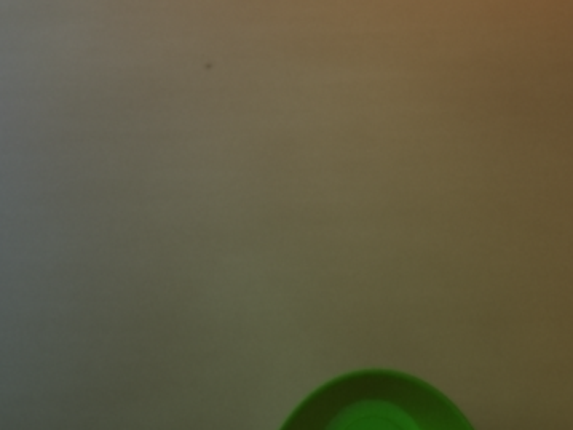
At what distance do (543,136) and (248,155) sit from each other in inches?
8.42

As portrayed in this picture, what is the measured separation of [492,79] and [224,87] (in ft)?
0.700

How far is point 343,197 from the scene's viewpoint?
10.30 inches

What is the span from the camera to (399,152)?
0.871 feet

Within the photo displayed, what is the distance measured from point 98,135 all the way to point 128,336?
14.7 cm

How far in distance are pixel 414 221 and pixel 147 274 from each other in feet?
0.542

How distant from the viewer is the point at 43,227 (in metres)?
0.294

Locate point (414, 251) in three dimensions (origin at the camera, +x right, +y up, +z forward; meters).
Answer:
(0.083, -0.021, 0.239)

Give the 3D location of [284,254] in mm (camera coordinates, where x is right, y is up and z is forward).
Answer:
(5, -21, 256)

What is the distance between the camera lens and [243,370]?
0.778 ft

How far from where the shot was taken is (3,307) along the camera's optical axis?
278mm

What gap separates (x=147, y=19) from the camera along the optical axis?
1.177 feet

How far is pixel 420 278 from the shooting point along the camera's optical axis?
233 mm

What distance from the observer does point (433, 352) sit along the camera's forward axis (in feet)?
0.717

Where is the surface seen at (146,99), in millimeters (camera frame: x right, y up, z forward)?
(-100, 93, 323)

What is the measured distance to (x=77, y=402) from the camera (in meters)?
0.250
